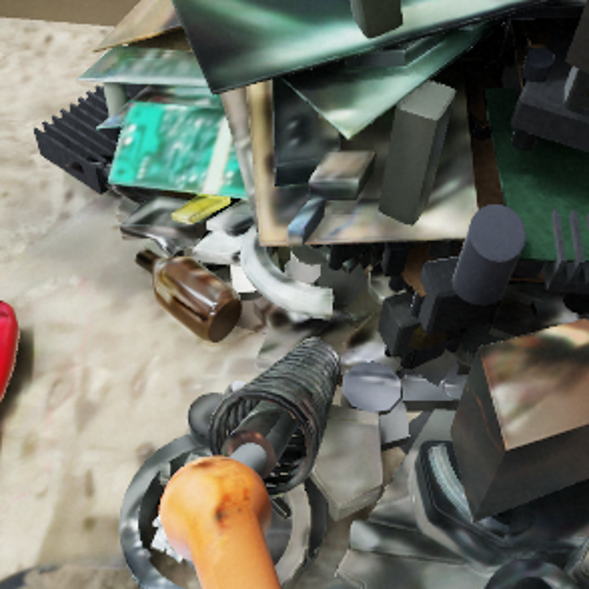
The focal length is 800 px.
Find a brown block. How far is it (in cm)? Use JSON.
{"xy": [583, 415], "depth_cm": 27.2}
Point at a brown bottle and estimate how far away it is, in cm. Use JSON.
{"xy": [173, 283], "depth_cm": 39.4}
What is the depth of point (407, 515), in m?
0.354
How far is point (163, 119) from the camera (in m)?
0.409
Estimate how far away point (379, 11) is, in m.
0.265
